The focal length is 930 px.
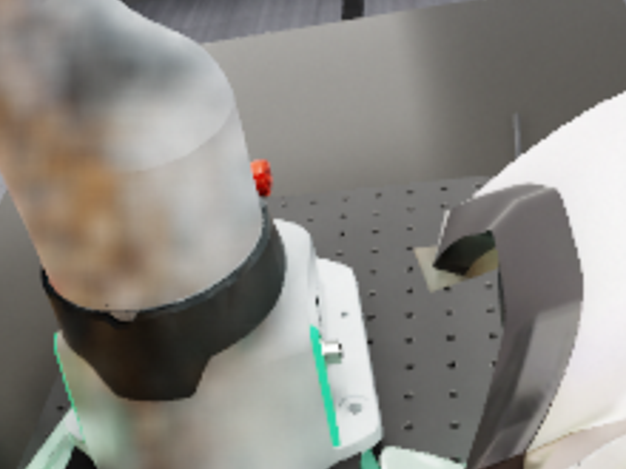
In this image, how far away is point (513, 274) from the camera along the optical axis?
13.61 inches

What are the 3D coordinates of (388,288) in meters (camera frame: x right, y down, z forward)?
(0.050, 0.038, 0.665)

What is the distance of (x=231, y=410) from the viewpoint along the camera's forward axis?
453 millimetres

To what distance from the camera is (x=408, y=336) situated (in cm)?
62.0

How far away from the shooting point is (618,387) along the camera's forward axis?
0.294m

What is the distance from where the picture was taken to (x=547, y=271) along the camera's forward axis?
1.096ft

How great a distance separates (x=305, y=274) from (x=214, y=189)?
0.415 feet

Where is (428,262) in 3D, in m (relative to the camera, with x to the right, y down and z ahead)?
(0.053, 0.014, 0.459)

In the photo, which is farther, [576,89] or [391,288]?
[576,89]

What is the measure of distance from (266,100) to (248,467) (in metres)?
0.567

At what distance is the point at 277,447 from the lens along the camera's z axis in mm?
474

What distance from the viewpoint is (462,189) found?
0.754m

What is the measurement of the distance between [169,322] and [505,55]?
0.642m

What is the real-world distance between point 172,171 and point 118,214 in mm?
29

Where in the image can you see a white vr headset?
(576, 373)

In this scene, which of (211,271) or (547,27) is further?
(547,27)

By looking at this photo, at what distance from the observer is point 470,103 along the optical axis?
89.3cm

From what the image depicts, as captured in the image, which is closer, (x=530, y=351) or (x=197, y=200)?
(x=530, y=351)
